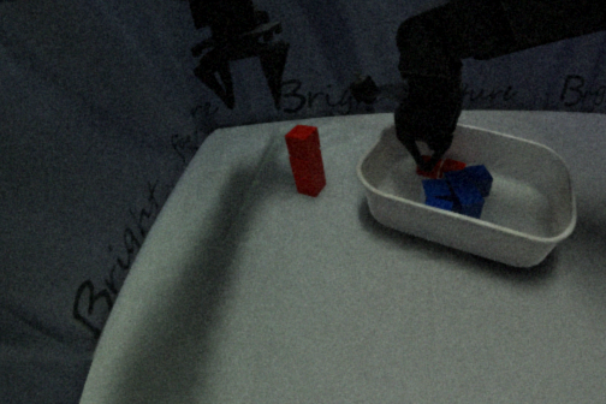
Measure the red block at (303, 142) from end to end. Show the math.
Physical span ≈ 4.4 cm
Edges: (303, 125), (303, 158)
Span in the image = 158 − 125 = 33 px
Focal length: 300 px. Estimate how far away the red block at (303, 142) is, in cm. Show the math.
Depth = focal length × physical span ÷ span in the image = 300 × 4.4 ÷ 33 = 40.0 cm
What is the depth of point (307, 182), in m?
0.405
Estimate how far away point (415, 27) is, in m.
0.245
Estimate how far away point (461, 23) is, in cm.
22.3
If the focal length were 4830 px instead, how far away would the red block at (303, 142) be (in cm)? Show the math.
Depth = focal length × physical span ÷ span in the image = 4830 × 4.4 ÷ 33 = 644.0 cm
